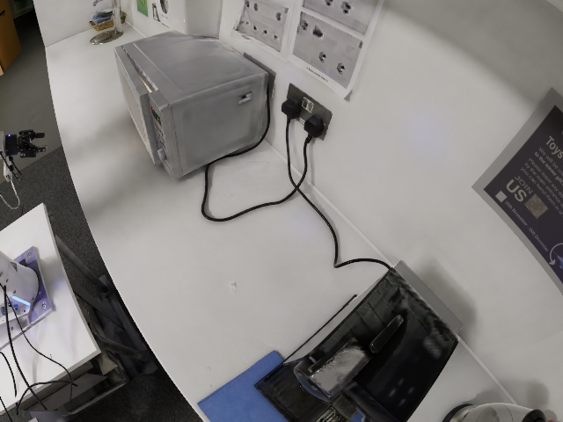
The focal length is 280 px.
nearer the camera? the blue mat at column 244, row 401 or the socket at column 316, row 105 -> The blue mat.
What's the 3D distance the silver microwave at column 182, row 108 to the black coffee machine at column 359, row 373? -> About 0.589 m.
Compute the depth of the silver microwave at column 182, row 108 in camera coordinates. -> About 0.565 m.
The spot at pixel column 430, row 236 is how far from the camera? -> About 0.549 m.
